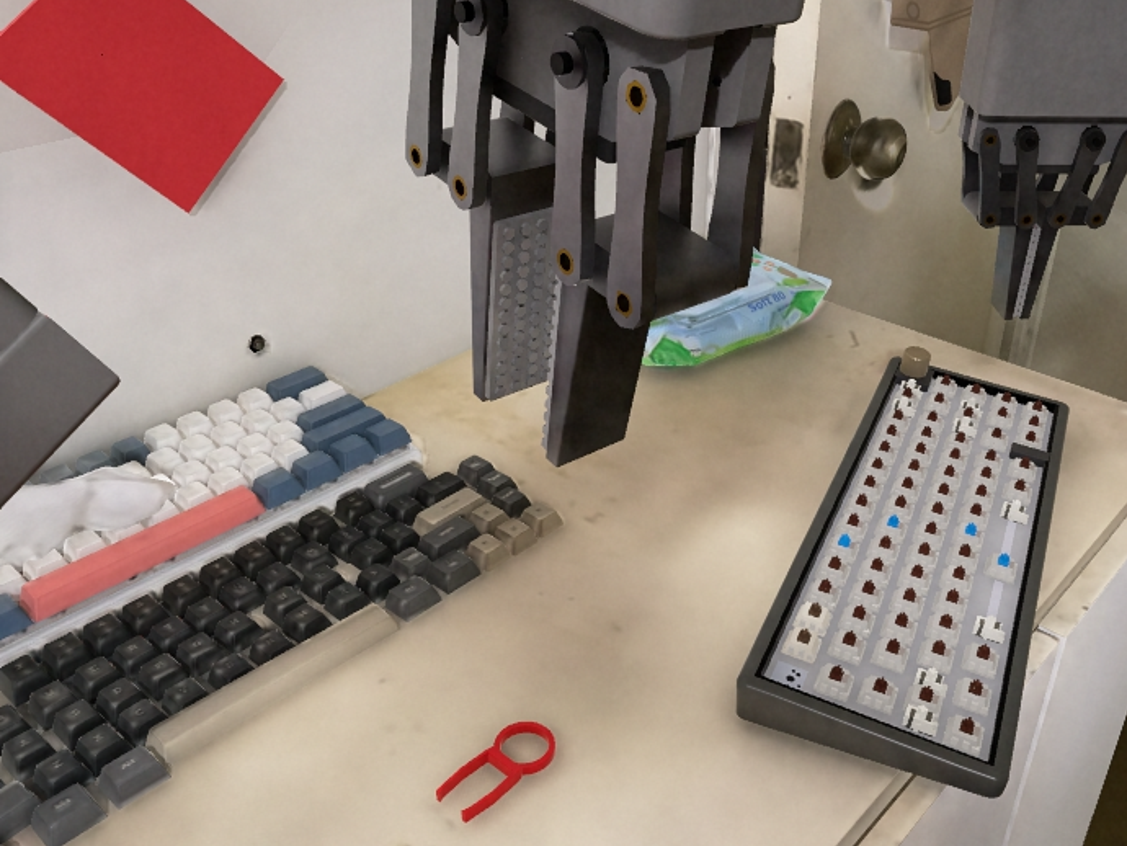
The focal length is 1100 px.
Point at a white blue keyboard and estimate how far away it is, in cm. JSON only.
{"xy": [296, 454], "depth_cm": 60.8}
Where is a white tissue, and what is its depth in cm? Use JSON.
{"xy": [48, 523], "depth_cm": 53.8}
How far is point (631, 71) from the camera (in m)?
0.21
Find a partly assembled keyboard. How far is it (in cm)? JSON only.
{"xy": [980, 500], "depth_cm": 59.9}
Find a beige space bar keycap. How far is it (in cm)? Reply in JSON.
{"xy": [222, 714], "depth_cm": 47.1}
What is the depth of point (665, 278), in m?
0.23
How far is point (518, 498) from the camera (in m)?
0.61
